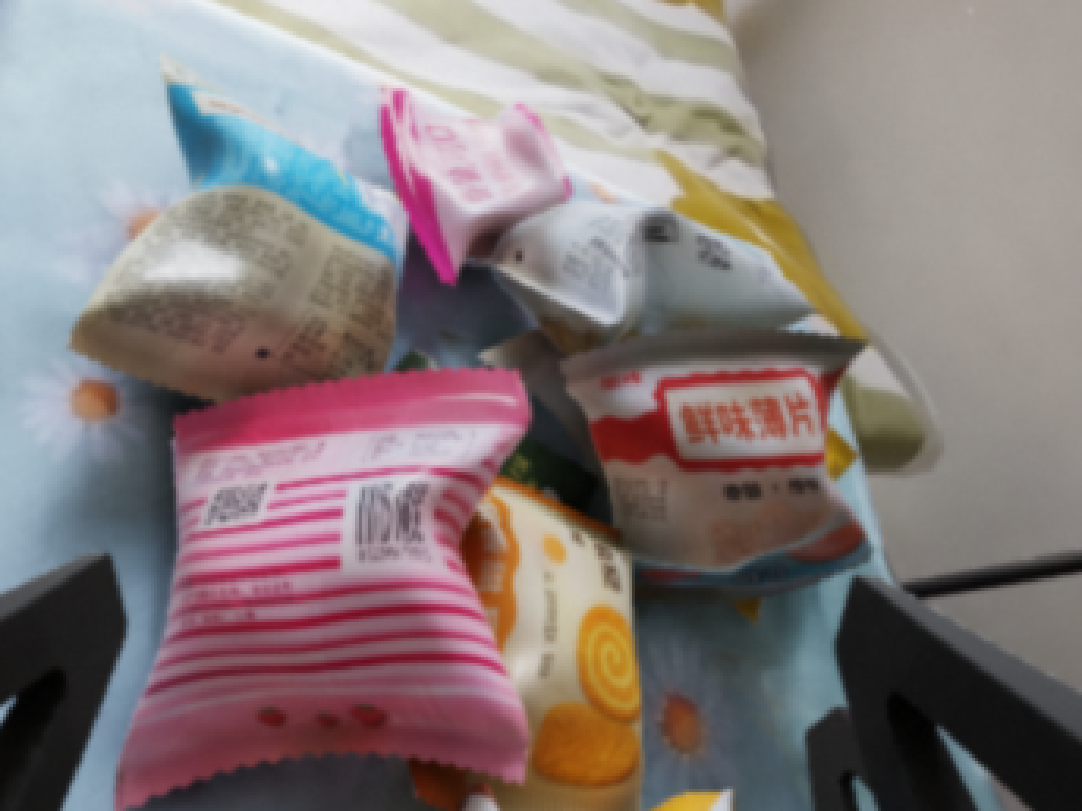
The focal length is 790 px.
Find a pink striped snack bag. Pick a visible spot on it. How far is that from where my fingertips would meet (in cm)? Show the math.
Where the fingertips would meet: at (483, 601), depth ≈ 10.8 cm
Pink striped snack bag: at (319, 485), depth ≈ 21.4 cm
Forward = object depth - fingertip depth = 21.4 - 10.8 = 10.6 cm
Right of the fingertips ≈ -4.8 cm
Down from the fingertips ≈ 0.2 cm
Total distance = √(forward² + right² + down²) = √(10.6² + (-4.8)² + 0.2²) = 11.6 cm
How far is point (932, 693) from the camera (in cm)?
8.6
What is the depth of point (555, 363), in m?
0.333
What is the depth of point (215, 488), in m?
0.228
